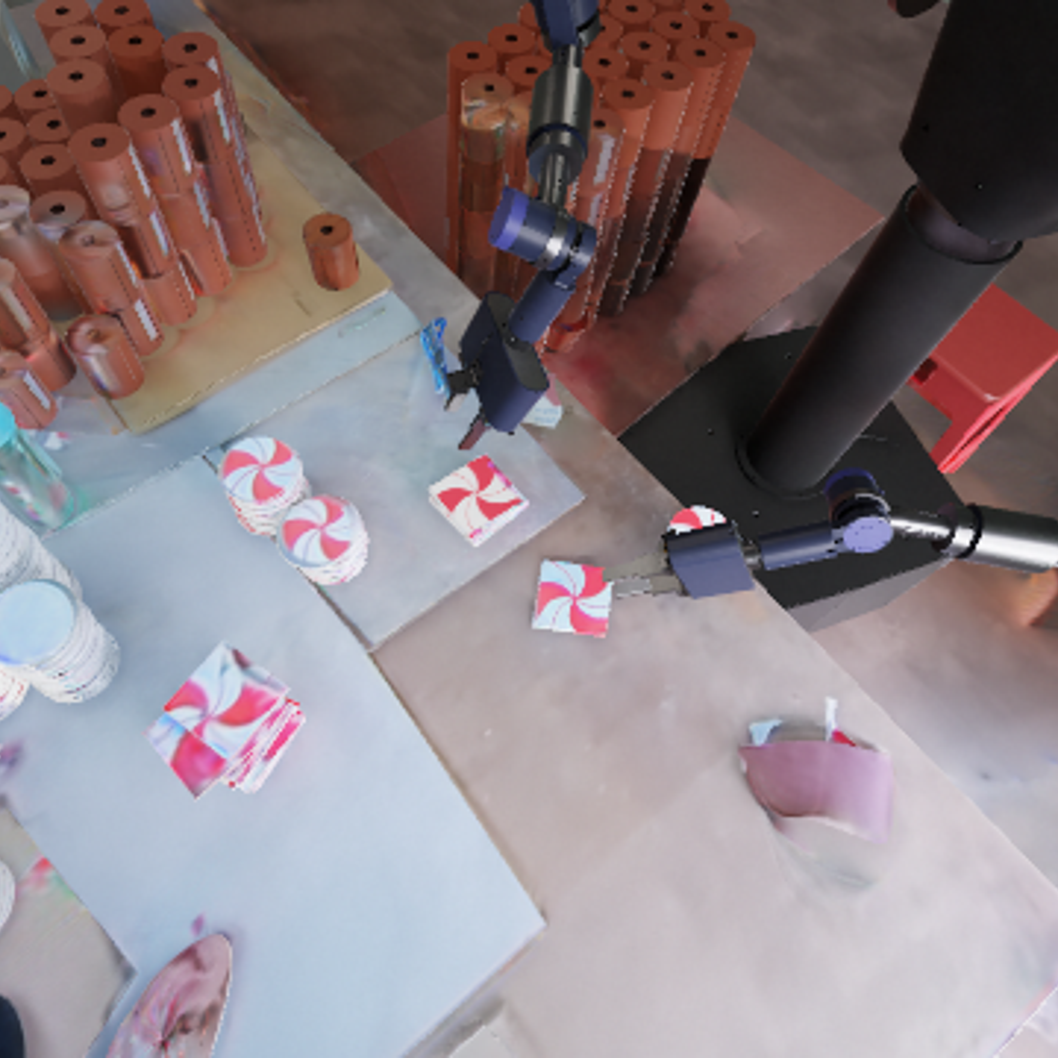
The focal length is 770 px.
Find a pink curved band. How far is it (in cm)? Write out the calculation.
Location: (786, 786)
Opposite edges: (743, 766), (892, 800)
Span in the image = √((892 - 743)² + (800 - 766)²) = 153 px
Real span ≈ 18.4 cm
Distance = focal length × real span / span in the image = 770 × 18.4 / 153 = 92.6 cm
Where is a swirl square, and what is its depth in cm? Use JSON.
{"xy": [589, 598], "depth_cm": 106.4}
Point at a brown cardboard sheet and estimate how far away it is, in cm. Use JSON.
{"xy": [289, 312], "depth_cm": 127.1}
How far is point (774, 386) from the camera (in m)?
1.592
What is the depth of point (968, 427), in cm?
158.5
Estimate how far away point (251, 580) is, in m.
1.062
